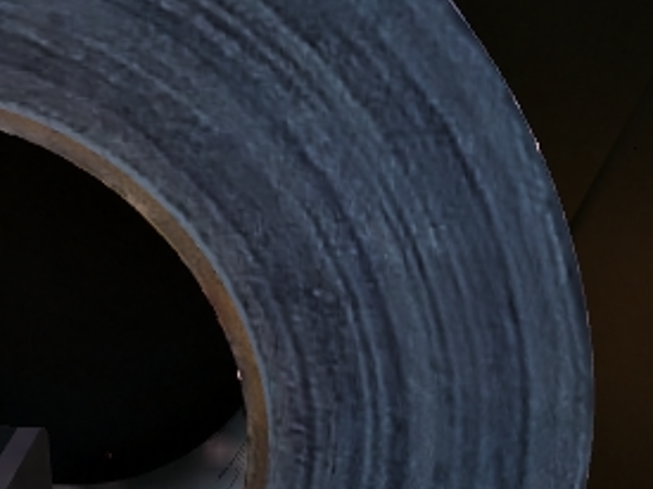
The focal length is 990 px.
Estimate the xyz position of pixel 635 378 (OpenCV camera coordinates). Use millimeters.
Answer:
(51, 22, 163)

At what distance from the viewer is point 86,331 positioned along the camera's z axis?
165mm

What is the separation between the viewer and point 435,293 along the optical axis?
4.28 inches

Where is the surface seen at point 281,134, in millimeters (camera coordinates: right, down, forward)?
(-5, -12, 103)

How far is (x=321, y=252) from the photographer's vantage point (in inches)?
4.24

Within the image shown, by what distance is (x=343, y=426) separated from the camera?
0.12m

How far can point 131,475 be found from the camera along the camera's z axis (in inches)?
6.86

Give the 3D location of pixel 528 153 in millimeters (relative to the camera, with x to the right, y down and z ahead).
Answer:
(21, -10, 103)

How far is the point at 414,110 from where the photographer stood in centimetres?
10.2

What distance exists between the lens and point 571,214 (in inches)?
6.08

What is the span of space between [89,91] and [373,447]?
51 mm

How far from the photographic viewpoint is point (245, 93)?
10.2 cm

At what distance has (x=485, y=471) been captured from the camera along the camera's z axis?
0.381 ft

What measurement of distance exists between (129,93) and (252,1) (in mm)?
16
